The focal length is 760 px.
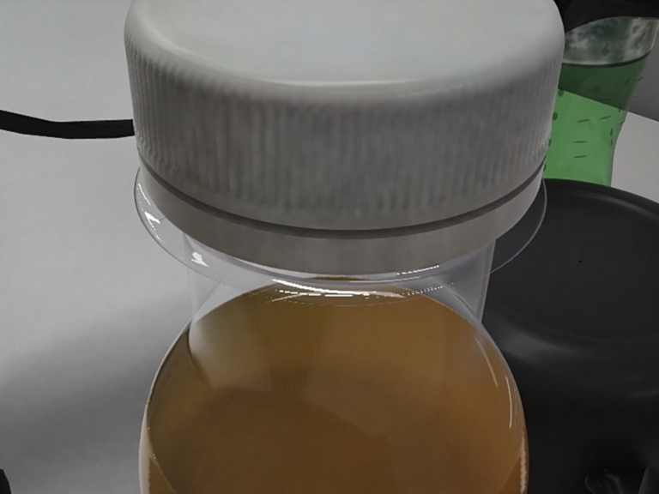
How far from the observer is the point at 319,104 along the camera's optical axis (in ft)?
0.17

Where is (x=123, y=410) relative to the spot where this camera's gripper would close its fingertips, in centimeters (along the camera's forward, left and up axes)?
(15.5, 7.4, -1.6)

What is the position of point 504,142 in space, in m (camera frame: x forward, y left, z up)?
(0.059, -0.014, 0.008)

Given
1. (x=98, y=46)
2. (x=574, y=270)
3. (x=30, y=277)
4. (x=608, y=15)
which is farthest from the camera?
(x=98, y=46)

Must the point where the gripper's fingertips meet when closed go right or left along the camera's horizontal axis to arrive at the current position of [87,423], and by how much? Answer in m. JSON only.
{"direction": "left", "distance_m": 0.085}

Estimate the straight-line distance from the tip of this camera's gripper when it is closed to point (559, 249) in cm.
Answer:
11.0

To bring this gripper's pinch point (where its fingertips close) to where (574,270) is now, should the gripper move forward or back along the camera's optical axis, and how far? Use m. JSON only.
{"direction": "forward", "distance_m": 0.074}

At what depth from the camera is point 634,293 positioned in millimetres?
186

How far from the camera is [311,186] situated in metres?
0.06

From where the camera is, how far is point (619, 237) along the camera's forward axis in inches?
8.03

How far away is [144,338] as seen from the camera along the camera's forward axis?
30.3 cm

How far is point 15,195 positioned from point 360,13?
1.179 ft

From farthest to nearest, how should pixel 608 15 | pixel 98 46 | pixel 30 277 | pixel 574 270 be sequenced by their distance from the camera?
pixel 98 46 > pixel 30 277 > pixel 608 15 > pixel 574 270

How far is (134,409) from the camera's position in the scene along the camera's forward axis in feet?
0.90

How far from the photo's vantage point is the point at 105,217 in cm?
37.0

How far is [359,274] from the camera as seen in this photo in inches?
2.40

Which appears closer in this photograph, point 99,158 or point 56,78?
point 99,158

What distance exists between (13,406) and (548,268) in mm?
195

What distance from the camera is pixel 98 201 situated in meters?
0.38

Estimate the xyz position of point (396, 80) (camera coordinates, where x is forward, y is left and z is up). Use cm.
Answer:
(5.3, -0.5, 1.2)

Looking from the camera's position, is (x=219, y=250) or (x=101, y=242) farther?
(x=101, y=242)

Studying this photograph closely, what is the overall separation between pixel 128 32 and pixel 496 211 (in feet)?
0.11

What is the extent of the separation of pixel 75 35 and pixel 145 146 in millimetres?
537

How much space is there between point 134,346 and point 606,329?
18.8 cm

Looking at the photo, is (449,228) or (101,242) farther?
(101,242)

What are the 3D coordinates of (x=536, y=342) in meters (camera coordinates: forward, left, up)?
(0.169, -0.046, -0.021)
